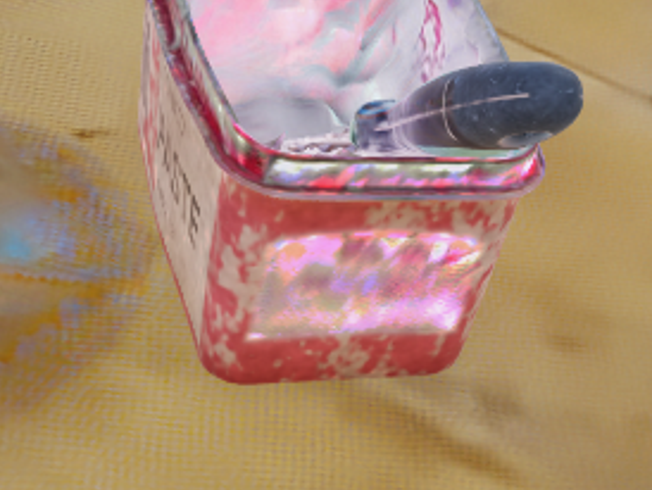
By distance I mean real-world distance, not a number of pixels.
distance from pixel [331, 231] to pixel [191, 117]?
about 5.6 cm
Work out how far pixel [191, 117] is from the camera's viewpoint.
about 64.2 cm
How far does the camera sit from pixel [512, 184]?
about 62.5 cm
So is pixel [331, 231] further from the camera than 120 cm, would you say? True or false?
false
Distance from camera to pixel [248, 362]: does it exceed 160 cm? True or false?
false
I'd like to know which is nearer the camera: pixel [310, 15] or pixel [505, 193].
pixel [505, 193]
